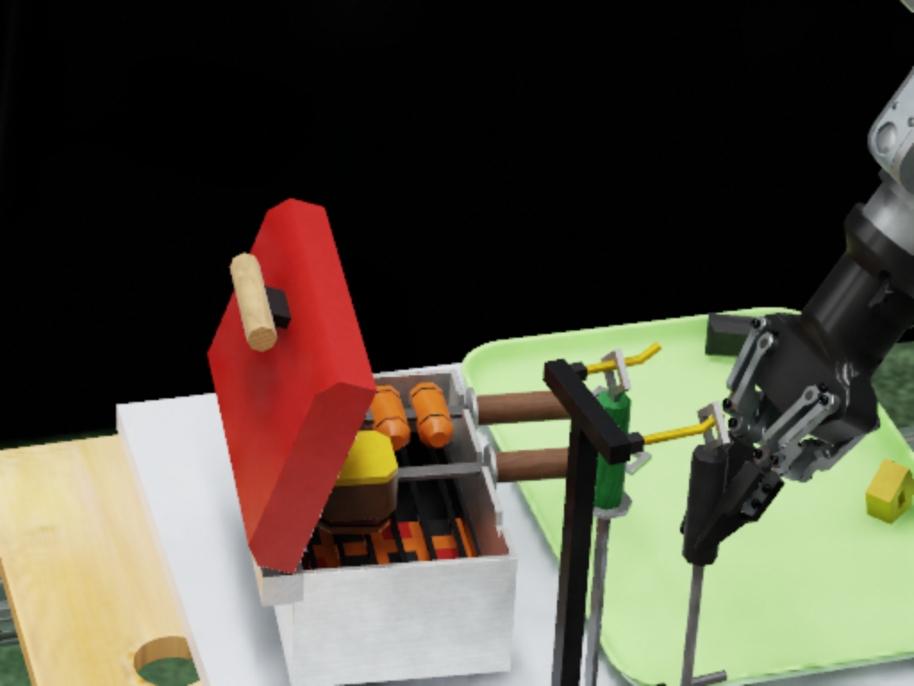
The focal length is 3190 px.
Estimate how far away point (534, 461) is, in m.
1.918
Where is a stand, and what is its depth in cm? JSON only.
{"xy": [591, 413], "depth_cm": 165.4}
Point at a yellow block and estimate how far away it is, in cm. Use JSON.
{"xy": [884, 504], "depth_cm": 201.4}
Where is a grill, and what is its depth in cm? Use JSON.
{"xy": [425, 563], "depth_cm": 182.8}
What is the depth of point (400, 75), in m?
2.969
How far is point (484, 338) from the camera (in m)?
3.207
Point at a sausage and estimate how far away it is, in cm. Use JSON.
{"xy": [431, 408], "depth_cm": 195.8}
